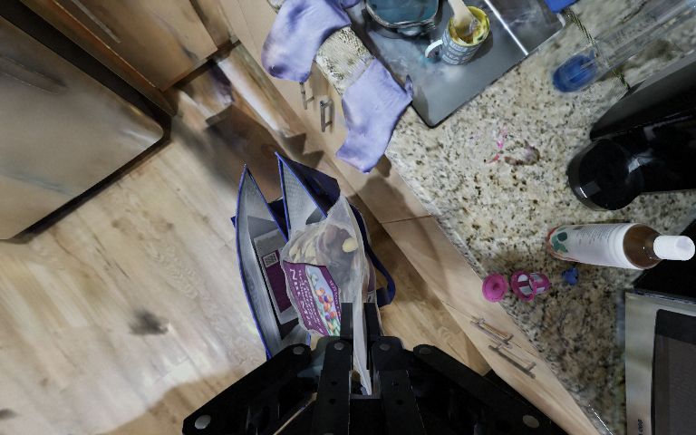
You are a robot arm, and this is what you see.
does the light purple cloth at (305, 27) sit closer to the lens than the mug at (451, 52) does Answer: Yes
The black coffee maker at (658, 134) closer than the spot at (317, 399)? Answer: No
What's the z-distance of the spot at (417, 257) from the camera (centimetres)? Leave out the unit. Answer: 115.3
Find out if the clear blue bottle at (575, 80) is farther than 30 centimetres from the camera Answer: Yes
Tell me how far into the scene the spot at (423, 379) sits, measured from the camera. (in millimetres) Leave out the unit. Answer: 142
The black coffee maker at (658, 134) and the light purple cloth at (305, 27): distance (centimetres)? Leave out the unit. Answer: 62.6
